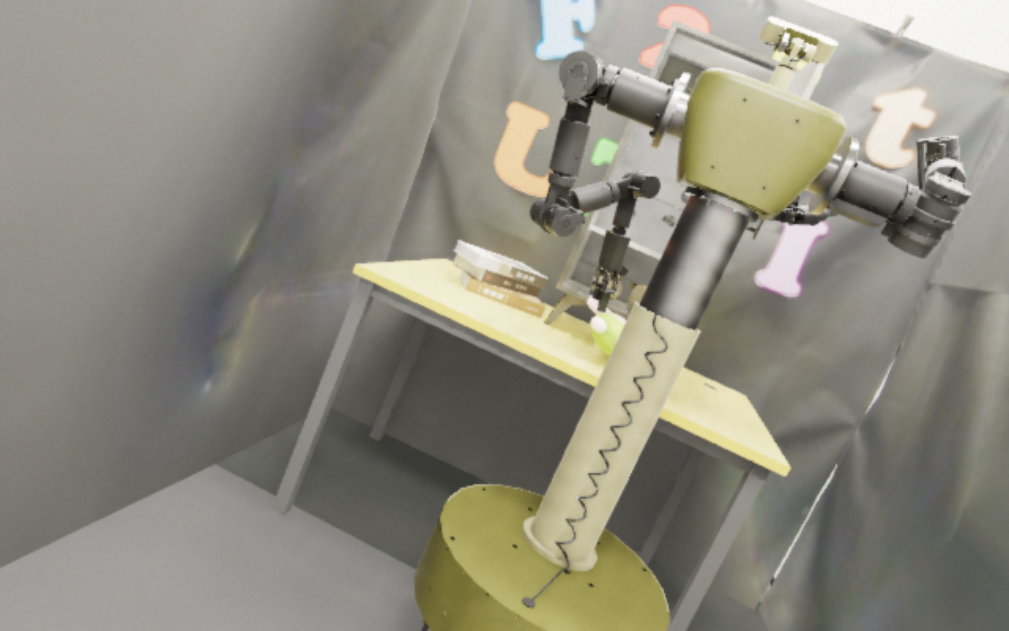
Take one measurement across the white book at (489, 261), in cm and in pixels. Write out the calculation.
Actual size ≈ 30.9 cm
Endpoints: (455, 249), (546, 281)
Apparent size = √((546 − 455)² + (281 − 249)²) = 96 px
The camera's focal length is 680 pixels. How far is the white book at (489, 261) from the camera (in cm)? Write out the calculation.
Distance from the camera = focal length × actual size ÷ apparent size = 680 × 30.9 ÷ 96 = 218.9 cm
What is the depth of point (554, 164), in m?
1.589
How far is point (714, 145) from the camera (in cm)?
137.7
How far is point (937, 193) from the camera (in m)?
1.352
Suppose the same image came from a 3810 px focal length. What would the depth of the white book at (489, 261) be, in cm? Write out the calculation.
Distance from the camera = focal length × actual size ÷ apparent size = 3810 × 30.9 ÷ 96 = 1226.3 cm
